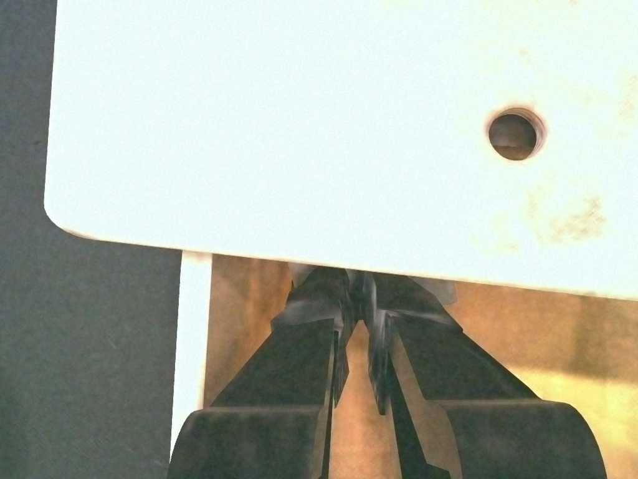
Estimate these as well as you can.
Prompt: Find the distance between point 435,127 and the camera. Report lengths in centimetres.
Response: approximately 10.9 cm

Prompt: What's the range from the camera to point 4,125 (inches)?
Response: approximately 9.3 in

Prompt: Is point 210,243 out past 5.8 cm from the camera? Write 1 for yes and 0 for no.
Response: 1

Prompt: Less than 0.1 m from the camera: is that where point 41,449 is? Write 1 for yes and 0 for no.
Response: 0

